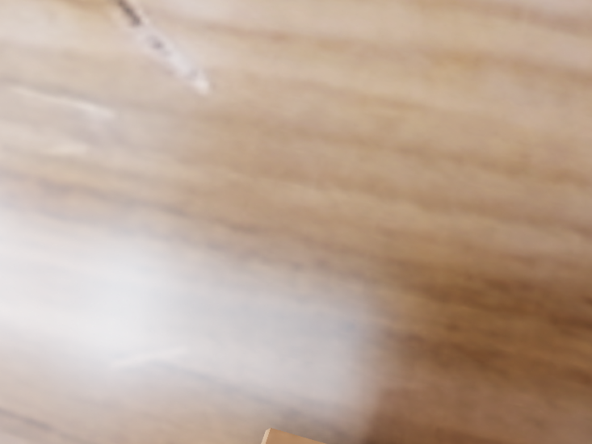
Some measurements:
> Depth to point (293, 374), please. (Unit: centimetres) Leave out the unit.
17.4
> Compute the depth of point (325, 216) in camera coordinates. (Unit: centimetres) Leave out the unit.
17.2
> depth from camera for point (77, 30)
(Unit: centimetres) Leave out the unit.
17.4
